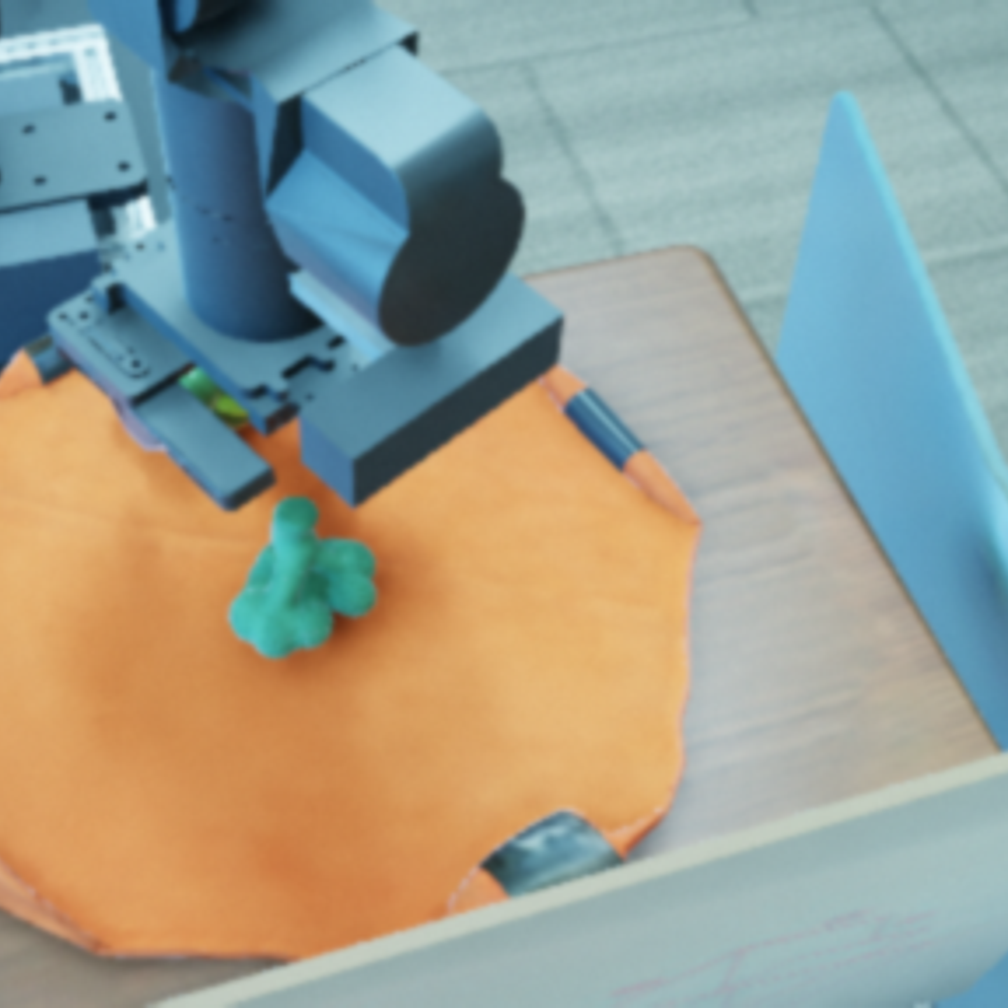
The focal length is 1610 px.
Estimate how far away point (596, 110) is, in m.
2.03
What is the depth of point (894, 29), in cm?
217.2
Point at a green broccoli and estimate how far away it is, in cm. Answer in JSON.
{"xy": [292, 610], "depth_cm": 59.3}
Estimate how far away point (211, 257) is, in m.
0.51
